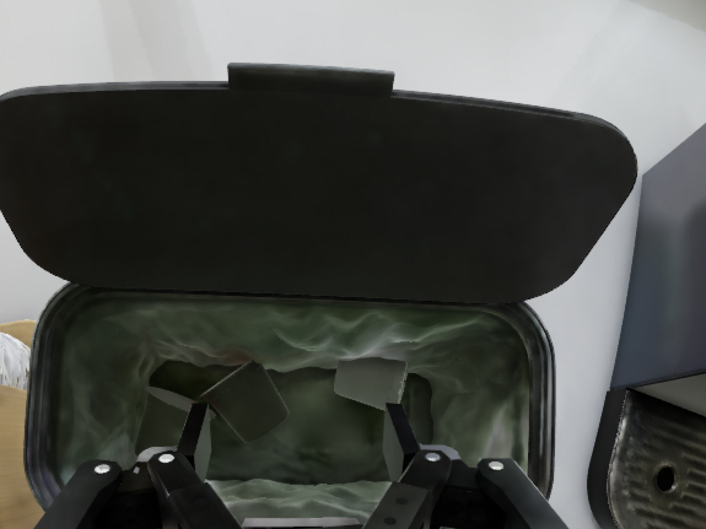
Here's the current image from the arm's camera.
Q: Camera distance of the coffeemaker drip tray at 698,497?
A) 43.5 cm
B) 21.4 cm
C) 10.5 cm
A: A
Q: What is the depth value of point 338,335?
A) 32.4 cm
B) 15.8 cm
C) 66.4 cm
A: A
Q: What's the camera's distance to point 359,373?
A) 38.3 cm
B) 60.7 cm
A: A
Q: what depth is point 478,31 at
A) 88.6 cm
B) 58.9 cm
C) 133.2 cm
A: B
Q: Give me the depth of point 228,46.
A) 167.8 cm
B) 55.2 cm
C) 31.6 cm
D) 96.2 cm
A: B
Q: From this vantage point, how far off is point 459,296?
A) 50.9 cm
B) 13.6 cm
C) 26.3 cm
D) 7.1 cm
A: C
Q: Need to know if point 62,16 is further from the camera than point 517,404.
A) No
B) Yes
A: B
